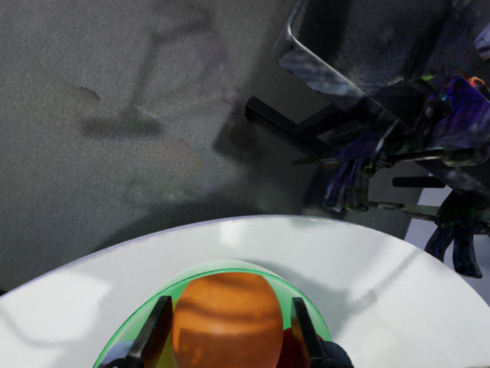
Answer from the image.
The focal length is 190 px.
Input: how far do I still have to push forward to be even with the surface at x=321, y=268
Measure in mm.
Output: 79 mm
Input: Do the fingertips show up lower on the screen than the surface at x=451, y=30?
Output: Yep
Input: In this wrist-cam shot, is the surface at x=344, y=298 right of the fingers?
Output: Yep
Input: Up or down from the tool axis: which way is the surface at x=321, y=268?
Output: Down
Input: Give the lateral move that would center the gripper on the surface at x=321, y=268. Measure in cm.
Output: 9.9 cm to the right
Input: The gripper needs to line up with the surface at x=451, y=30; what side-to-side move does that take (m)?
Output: 0.235 m to the right
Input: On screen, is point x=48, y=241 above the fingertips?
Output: Yep
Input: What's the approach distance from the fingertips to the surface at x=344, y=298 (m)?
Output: 0.077 m
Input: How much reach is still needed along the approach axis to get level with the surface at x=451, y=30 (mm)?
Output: 122 mm
